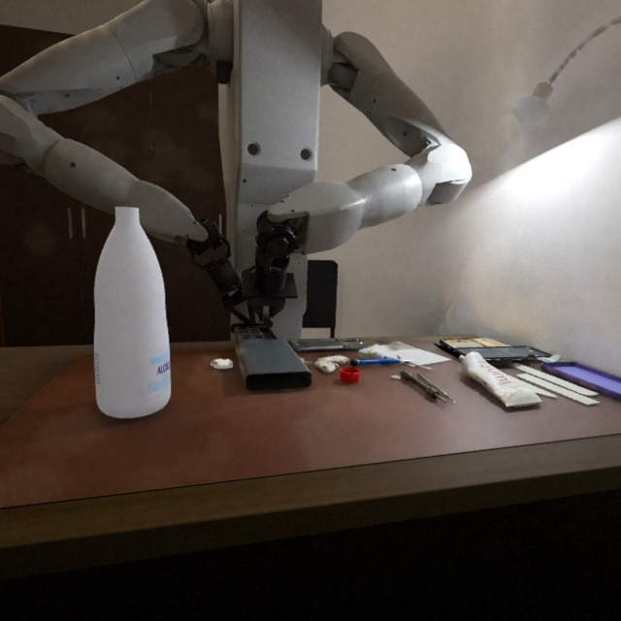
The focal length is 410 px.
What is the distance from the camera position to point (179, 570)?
14.17 inches

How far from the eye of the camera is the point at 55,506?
32.2 centimetres

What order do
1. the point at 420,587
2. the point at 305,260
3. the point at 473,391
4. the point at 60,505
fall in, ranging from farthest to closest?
the point at 305,260 > the point at 473,391 > the point at 420,587 > the point at 60,505

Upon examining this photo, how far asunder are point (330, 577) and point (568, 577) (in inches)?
11.81

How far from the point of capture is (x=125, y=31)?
2.752ft

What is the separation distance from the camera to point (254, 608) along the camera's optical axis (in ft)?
1.263

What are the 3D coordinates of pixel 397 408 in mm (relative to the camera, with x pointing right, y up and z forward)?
(114, -128, 536)

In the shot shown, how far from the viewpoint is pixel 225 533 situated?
0.317 meters

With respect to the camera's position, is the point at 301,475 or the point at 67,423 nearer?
the point at 301,475

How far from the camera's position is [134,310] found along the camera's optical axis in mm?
455

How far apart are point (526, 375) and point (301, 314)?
54.3 centimetres

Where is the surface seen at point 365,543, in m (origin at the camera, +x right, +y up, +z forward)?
(0.054, -0.231, 0.403)

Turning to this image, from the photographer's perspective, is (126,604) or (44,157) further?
(44,157)

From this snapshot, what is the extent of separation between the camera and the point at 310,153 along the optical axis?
936 mm

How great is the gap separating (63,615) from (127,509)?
4.66 inches

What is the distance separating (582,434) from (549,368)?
0.818 ft

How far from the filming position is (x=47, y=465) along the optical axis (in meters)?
0.377
